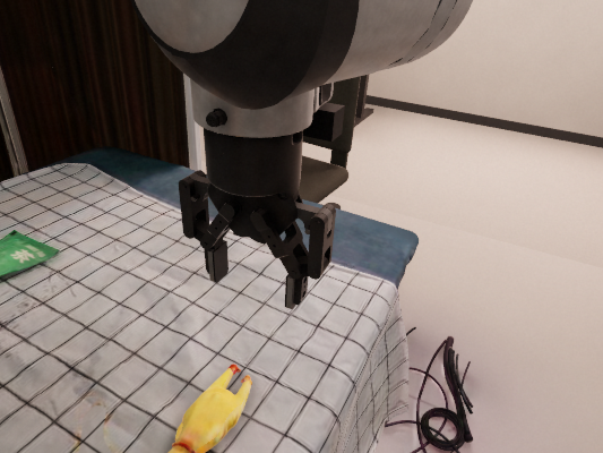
Measure the yellow rubber chicken at x=200, y=419 to the green snack packet at x=29, y=250, straight line. Answer in a sentence.
The green snack packet at x=29, y=250 lies at a distance from the yellow rubber chicken at x=200, y=419 of about 38.5 cm.
How far is the yellow rubber chicken at x=200, y=419 beyond the point at x=209, y=9 as seen from the camera? Answer in a sentence.
Subtracting the depth of the point at x=209, y=9 from that of the yellow rubber chicken at x=200, y=419 gives 24.4 cm.
distance camera the green snack packet at x=29, y=250
Answer in a sentence.
From the viewpoint of this photo, the green snack packet at x=29, y=250 is 59.2 cm away.
How far off is the point at x=244, y=223 from whoever took this picture? Answer in a sentence.
The distance between the lens and the point at x=244, y=223 is 35.5 cm.
